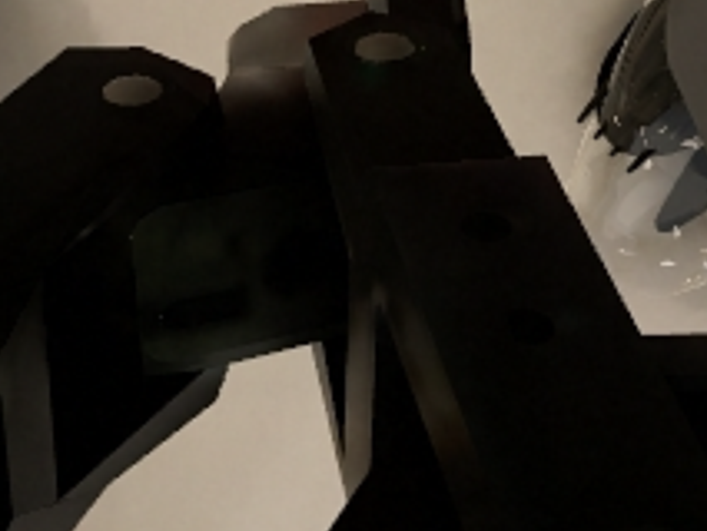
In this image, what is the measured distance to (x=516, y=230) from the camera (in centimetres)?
9.8

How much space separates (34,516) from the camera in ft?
0.375

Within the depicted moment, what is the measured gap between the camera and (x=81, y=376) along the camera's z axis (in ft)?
0.422

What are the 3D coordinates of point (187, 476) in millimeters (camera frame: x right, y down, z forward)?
(-47, 60, 494)

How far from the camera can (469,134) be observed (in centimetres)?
11.5

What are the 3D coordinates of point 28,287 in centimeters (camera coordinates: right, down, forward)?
(-2.0, 0.1, 10.4)

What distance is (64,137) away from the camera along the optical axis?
0.371ft

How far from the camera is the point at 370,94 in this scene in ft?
0.390

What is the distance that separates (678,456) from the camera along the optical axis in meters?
0.084

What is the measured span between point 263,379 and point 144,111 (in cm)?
35.1

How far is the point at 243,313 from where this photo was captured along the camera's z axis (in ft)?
0.415

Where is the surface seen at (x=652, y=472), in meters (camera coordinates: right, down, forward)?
(0.014, 0.010, 0.083)

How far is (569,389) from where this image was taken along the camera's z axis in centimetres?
8.7
